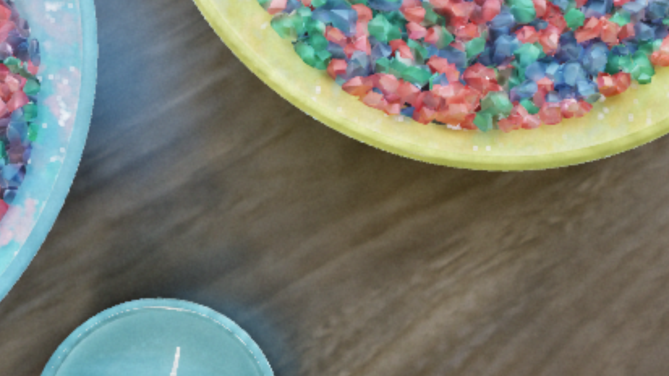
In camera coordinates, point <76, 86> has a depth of 0.27 metres.
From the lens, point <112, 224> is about 0.32 metres away.
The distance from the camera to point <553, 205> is 0.32 metres.
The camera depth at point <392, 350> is 0.32 metres.
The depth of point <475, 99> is 0.29 metres.
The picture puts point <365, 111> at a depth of 0.27 metres.
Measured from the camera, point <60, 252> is 0.32 metres away.
